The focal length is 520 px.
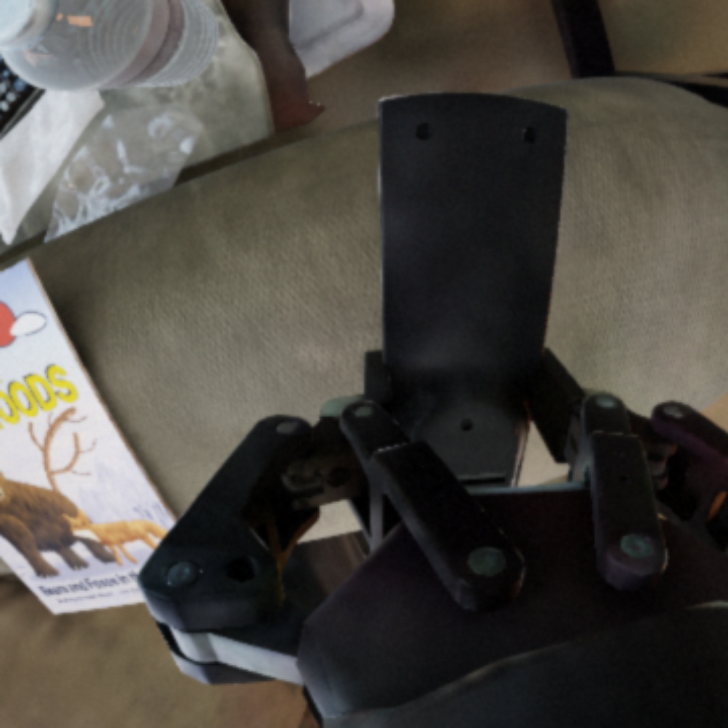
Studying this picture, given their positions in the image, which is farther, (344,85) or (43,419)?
(344,85)

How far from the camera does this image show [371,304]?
0.228 meters

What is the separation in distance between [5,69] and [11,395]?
0.218 m

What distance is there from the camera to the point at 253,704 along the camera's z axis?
58.7 cm

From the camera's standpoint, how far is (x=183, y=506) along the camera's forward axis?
28.0 cm

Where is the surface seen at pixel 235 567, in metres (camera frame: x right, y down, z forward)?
(-0.022, 0.034, 0.081)

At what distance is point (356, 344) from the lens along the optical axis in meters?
0.238

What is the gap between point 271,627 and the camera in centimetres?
7.7

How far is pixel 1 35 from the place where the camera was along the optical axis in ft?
0.368

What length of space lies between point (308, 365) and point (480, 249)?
0.126 m

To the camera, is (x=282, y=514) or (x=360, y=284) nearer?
(x=282, y=514)

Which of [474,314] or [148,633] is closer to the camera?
[474,314]

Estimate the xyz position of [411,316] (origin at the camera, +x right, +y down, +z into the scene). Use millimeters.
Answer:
(13, -13, 144)

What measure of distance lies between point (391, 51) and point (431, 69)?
75 millimetres

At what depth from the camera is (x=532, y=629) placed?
0.067 meters

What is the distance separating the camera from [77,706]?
37.3cm

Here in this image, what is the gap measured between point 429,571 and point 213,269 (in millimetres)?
187
